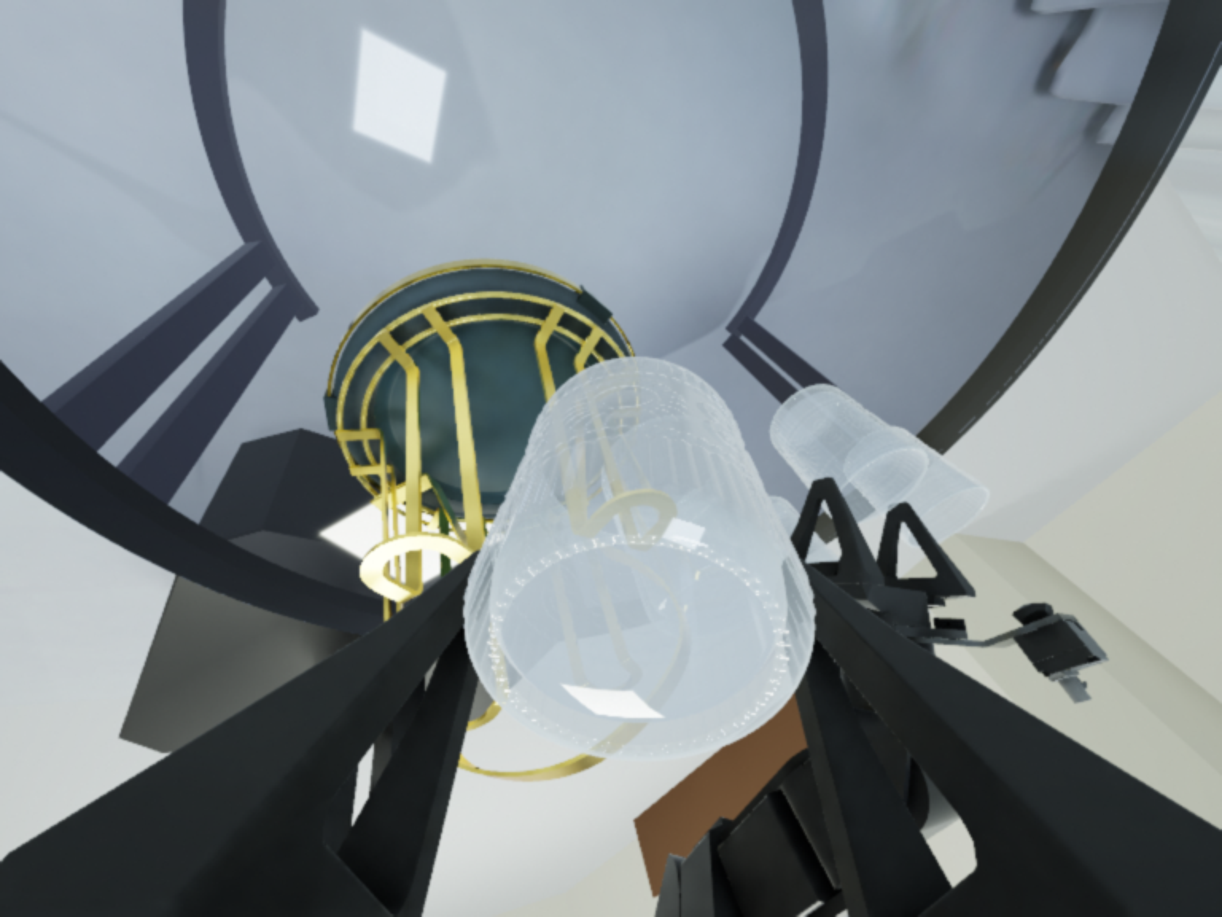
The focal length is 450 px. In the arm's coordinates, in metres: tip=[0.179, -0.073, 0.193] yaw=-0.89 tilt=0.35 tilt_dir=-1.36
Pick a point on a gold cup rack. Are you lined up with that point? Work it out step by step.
Gold cup rack: pixel (470, 543)
Going straight down, the gripper lands at: (528, 295)
Offset right in the picture ≈ -0.045 m
Offset up in the picture ≈ -0.033 m
Picture right, in the arm's axes = (cos(yaw), sin(yaw)) = (cos(-0.89), sin(-0.89)) = (0.629, -0.777)
Picture up, in the arm's axes = (-sin(yaw), cos(yaw)) = (0.777, 0.629)
Move = offset right × picture right + offset up × picture up = -0.045 × (0.629, -0.777) + (-0.033) × (0.777, 0.629) = (-0.054, 0.014) m
Target = tip + move = (0.179, -0.073) + (-0.054, 0.014) = (0.125, -0.059) m
Length of the move = √((-0.054)² + 0.014²) = 0.056 m
Lined up (within 0.02 m)? 0.056 ≥ 0.02, so no
